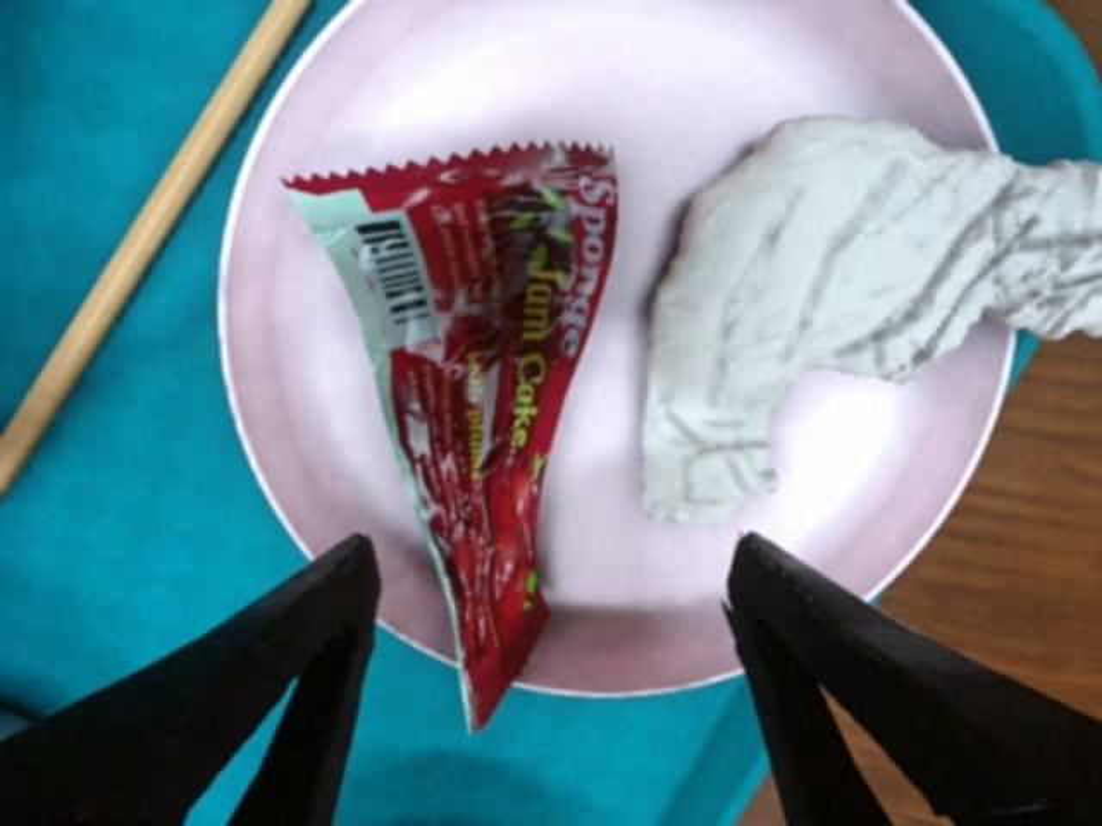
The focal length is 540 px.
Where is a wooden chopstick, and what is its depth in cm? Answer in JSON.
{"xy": [111, 286], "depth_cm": 13.7}
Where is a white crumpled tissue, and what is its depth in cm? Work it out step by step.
Position in the image: (760, 305)
Edges: (768, 131), (895, 383)
Size in pixels = sqrt((895 - 768)**2 + (383 - 131)**2) = 282 px
Actual size ~ 6.5 cm
Distance from the camera = focal length * actual size / size in pixels = 540 * 6.5 / 282 = 12.4 cm
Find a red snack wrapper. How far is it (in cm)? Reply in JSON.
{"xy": [474, 365], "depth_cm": 12.5}
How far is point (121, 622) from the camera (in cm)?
16.8
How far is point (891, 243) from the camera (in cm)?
11.4
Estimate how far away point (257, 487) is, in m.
0.158
